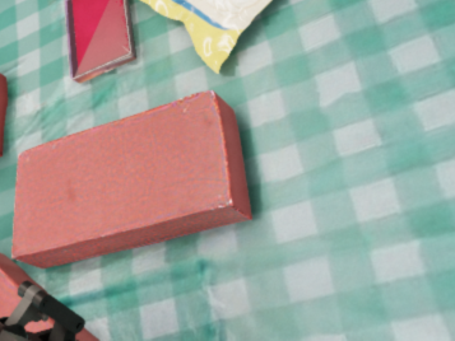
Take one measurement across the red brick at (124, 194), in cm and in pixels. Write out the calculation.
Real size: about 12.4 cm
Edges: (107, 123), (138, 247)
Size in the image = sqrt((138 - 107)^2 + (247 - 123)^2) = 128 px
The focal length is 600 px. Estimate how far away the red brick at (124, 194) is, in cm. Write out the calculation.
Depth = focal length * real size / size in the image = 600 * 12.4 / 128 = 58.1 cm
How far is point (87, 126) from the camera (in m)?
0.675
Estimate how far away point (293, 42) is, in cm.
59.7
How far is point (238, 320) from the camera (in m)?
0.507
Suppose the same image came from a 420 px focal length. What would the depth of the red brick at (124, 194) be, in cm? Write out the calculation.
Depth = focal length * real size / size in the image = 420 * 12.4 / 128 = 40.7 cm
